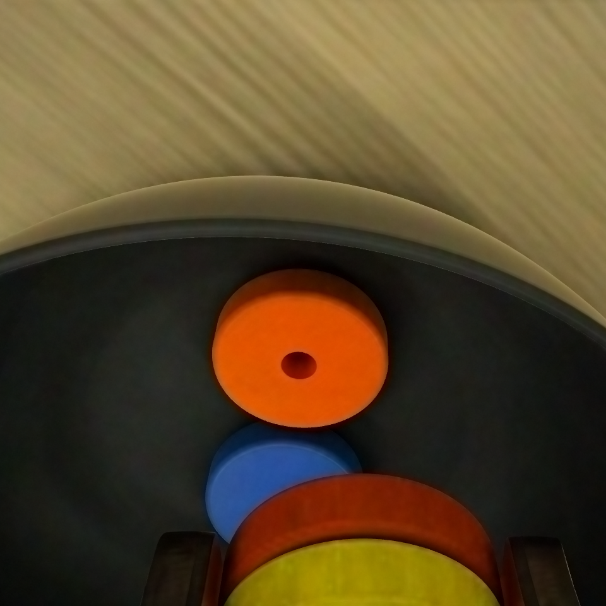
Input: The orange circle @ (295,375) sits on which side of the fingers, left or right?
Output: left
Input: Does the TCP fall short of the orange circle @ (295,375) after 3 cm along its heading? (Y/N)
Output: Y
